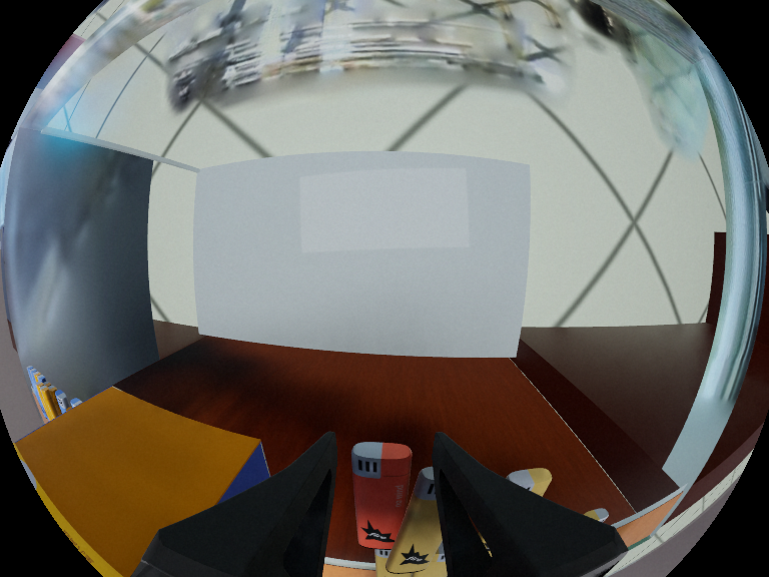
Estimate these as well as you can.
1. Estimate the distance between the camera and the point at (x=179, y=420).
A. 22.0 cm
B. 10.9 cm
B.
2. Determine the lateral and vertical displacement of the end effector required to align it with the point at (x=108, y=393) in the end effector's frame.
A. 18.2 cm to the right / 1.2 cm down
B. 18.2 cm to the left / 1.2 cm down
B.
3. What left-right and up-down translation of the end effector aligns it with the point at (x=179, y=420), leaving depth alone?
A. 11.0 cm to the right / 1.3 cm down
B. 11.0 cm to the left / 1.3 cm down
B.
